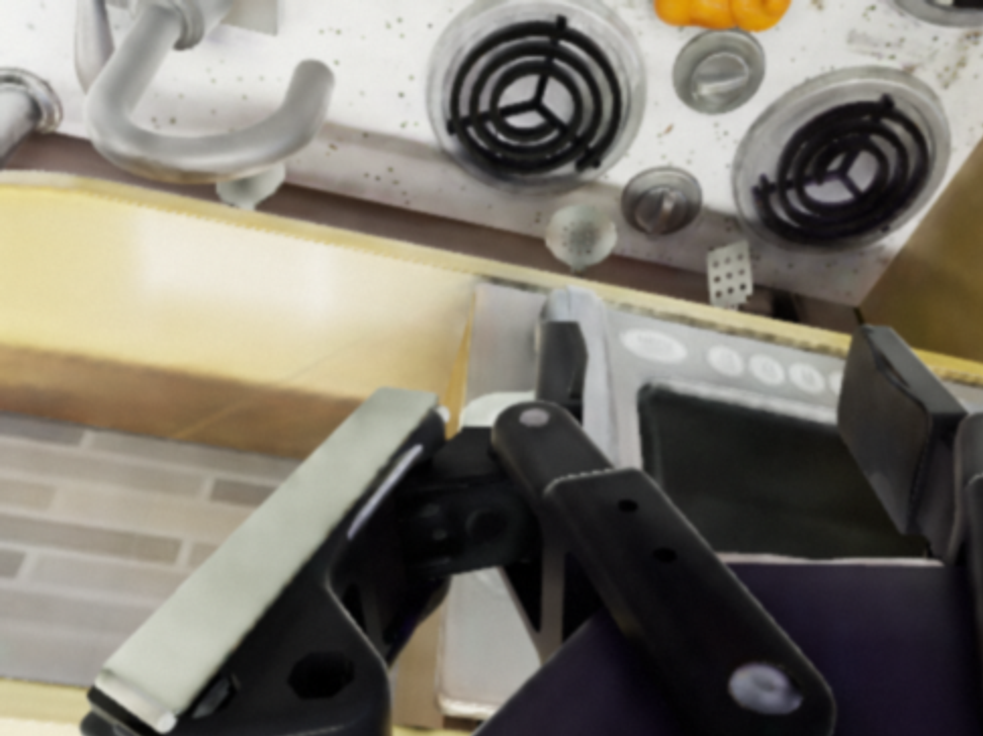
* **fingertip-to-hob knob at pixel (710, 85) lateral offset:** 0.059 m to the right
* **the tap spout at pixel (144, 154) lateral displacement relative to the gripper:** 0.195 m to the left
* **the hanging perforated disc at pixel (599, 253) sideways correction:** 0.003 m to the left
* **lateral and vertical gripper move to the spot at pixel (164, 575):** 0.187 m to the left, 0.157 m down
